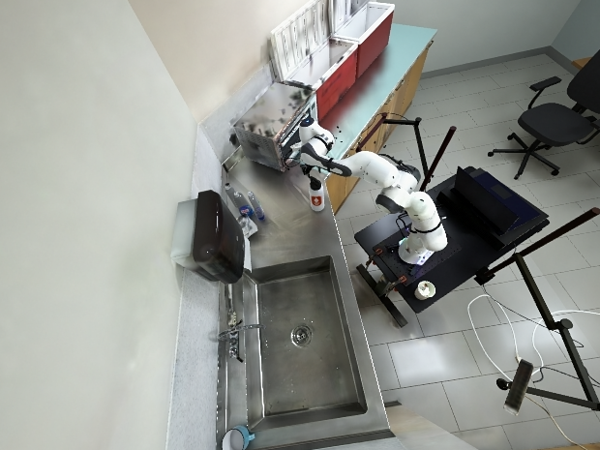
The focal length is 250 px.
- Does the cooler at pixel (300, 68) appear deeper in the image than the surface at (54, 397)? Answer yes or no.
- yes
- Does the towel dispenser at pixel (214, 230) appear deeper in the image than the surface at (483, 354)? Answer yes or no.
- no
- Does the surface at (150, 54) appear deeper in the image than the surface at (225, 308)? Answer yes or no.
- no
